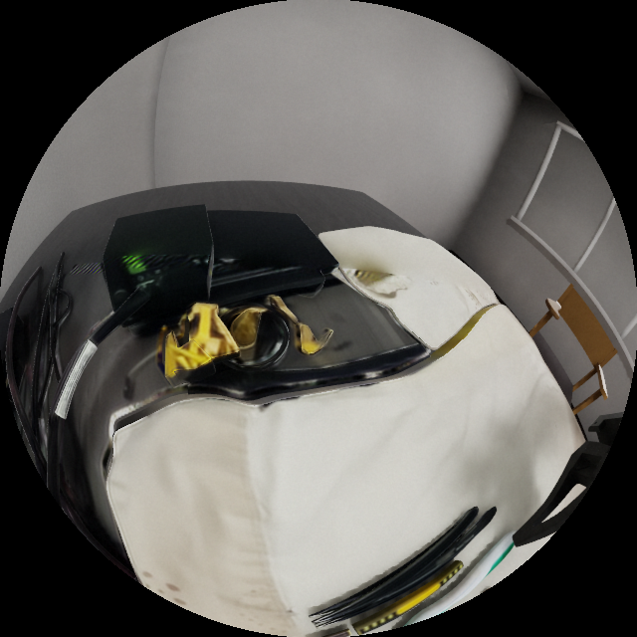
Query: How much distance lies between the crumpled cream fabric at pixel x=371, y=258 and the black bench fixture at pixel x=283, y=245, point to point, in mm?
Result: The distance separating the crumpled cream fabric at pixel x=371, y=258 and the black bench fixture at pixel x=283, y=245 is roughly 98 mm.
Query: How far back from the lens is pixel x=407, y=393, in mm?
Result: Pixel x=407, y=393 lies at roughly 131 mm from the camera.
Query: Is the black tweezers at pixel x=462, y=522 more remote from the camera than the wooden chair at pixel x=561, y=306? Answer yes or no.
Result: no
